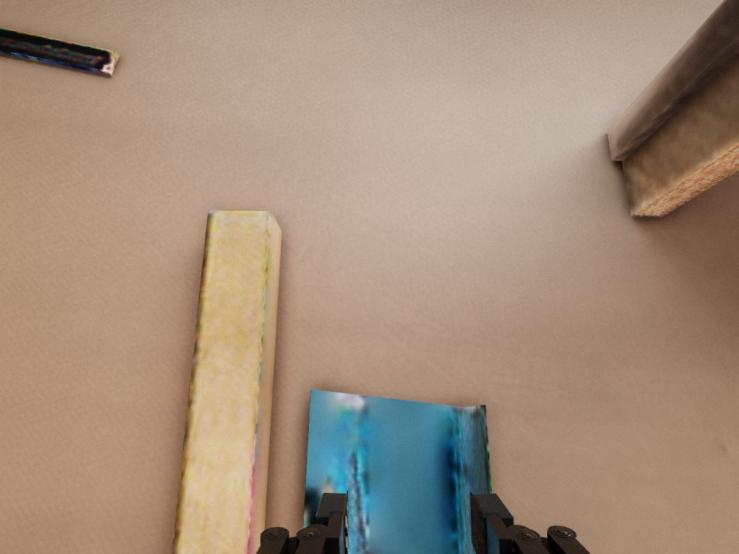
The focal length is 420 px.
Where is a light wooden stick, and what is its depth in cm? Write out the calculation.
Position in the image: (243, 413)
Edges: (190, 379), (272, 387)
Size in the image = √((272 − 190)² + (387 − 379)²) = 82 px
True size ≈ 4.0 cm
Distance = focal length × true size ÷ size in the image = 420 × 4.0 ÷ 82 = 20.5 cm
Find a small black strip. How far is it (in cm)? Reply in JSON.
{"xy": [81, 56], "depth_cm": 27.5}
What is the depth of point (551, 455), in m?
0.21
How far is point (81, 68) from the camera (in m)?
0.27
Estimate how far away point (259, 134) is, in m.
0.26
